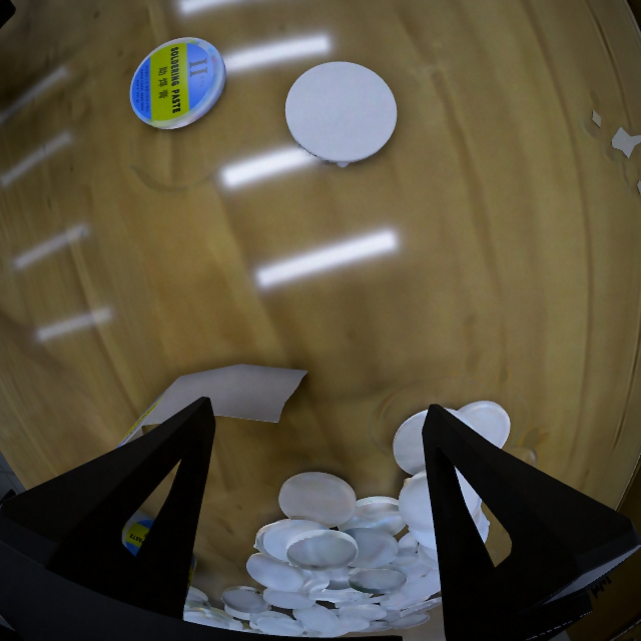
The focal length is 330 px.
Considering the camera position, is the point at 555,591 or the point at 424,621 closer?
the point at 555,591

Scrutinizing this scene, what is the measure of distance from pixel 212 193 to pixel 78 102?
0.116 meters

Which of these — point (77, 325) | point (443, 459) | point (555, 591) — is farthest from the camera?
point (77, 325)

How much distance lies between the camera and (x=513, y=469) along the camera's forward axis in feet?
0.198

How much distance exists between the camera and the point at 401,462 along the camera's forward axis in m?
0.199

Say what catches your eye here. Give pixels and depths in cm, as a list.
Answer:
- labelled lid (160,84): 12.8 cm
- white lid (319,505): 20.7 cm

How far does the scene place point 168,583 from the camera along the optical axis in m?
0.066

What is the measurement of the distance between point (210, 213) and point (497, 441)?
0.230 m

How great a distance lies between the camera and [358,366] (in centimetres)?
18.5

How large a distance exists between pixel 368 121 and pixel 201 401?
14.2cm

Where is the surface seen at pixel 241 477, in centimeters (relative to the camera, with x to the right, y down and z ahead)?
(-5.5, 11.0, 21.1)

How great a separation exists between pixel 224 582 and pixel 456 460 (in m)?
0.332

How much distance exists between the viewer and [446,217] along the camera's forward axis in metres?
0.160

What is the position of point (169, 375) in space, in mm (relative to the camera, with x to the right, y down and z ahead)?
(-92, 33, 186)

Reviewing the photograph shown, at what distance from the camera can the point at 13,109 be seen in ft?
0.414

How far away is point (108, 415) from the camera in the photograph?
196 mm

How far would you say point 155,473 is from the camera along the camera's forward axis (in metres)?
0.065

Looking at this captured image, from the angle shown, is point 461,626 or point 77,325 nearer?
point 461,626
